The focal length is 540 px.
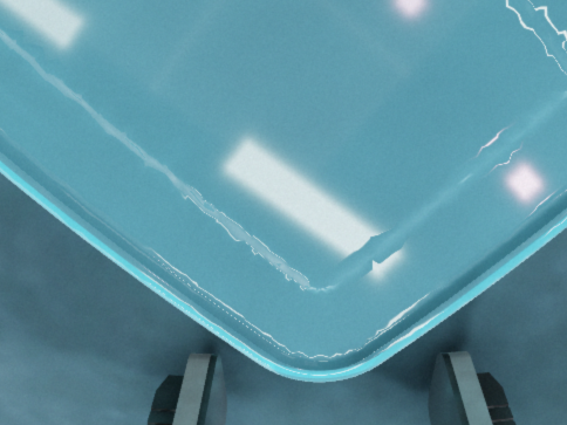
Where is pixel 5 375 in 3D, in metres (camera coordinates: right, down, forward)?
(-0.082, 0.047, 0.141)

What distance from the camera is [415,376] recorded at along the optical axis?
132 mm

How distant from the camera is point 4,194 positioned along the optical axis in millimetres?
110

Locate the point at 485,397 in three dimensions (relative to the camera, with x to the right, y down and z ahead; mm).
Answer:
(45, 42, 111)

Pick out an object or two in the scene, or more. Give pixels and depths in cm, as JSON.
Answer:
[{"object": "lid", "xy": [424, 32], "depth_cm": 8.3}]

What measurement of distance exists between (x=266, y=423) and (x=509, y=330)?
7.0cm

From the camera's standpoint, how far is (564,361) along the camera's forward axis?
0.129m

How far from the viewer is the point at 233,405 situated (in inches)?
5.52

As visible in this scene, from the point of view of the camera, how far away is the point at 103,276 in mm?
120

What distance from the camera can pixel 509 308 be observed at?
0.395 feet

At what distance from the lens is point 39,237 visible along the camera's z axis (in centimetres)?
11.5

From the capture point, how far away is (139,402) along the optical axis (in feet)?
0.465
